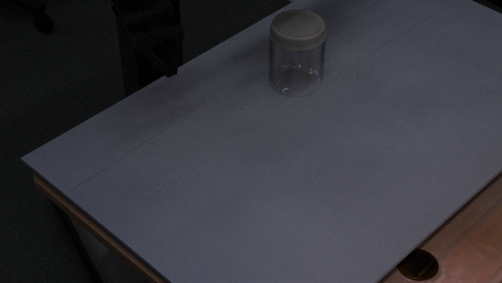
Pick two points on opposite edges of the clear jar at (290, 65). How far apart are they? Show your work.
True size ~ 8.2 cm
Opposite edges: (269, 65), (323, 67)
Size in the image = sqrt((323 - 269)**2 + (67 - 65)**2) = 54 px
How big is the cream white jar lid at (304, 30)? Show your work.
True size ~ 8.2 cm
Opposite edges: (270, 30), (325, 30)
Size in the image = 325 - 270 = 55 px
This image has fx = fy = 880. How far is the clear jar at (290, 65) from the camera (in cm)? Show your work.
Depth = focal length * true size / size in the image = 880 * 8.2 / 54 = 133.6 cm
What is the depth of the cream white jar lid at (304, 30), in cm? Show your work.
Depth = focal length * true size / size in the image = 880 * 8.2 / 55 = 131.2 cm
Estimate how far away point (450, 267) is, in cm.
110.8
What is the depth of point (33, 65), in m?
2.515
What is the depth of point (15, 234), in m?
2.020
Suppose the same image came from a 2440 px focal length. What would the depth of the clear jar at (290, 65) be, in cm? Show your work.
Depth = focal length * true size / size in the image = 2440 * 8.2 / 54 = 370.5 cm
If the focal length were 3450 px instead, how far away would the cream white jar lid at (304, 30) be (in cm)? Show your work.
Depth = focal length * true size / size in the image = 3450 * 8.2 / 55 = 514.4 cm
